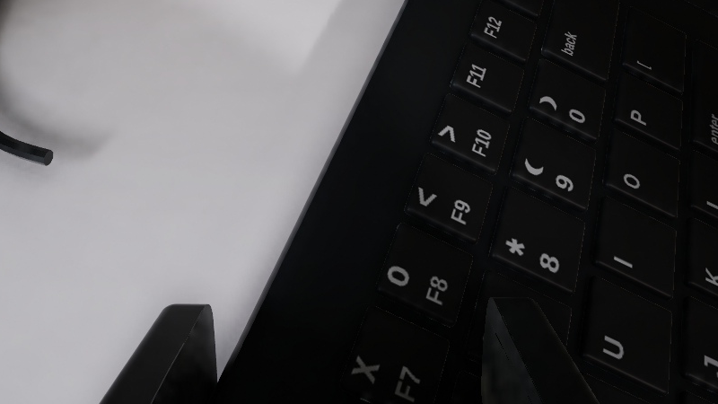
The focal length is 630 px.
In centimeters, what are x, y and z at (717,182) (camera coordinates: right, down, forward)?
(7.6, -0.4, 13.4)

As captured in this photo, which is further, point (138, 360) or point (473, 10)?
point (473, 10)

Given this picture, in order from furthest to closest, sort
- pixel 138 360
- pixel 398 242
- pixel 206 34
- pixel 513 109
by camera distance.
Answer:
pixel 206 34 → pixel 513 109 → pixel 398 242 → pixel 138 360

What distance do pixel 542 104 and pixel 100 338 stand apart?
95 millimetres

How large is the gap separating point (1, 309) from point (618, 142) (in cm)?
12.1

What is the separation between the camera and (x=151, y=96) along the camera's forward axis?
14.0 centimetres

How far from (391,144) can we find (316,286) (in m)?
0.032

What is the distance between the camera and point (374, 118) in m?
0.118

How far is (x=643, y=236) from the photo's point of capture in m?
0.120

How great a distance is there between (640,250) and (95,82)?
0.117 metres

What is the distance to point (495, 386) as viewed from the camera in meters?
0.083

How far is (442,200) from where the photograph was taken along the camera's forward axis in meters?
0.111

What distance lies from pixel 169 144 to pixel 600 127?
0.092m

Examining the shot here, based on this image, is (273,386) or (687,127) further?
(687,127)

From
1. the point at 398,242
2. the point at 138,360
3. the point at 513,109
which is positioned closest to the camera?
the point at 138,360

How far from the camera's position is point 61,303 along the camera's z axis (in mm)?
112

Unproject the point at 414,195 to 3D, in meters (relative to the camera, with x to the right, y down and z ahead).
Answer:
(0.010, -0.001, 0.110)

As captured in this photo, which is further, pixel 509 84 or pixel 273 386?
pixel 509 84

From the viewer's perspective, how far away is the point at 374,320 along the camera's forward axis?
0.096m

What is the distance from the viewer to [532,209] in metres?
0.115

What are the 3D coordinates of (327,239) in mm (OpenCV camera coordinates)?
(-5, 6, 102)

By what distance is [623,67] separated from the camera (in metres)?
0.146
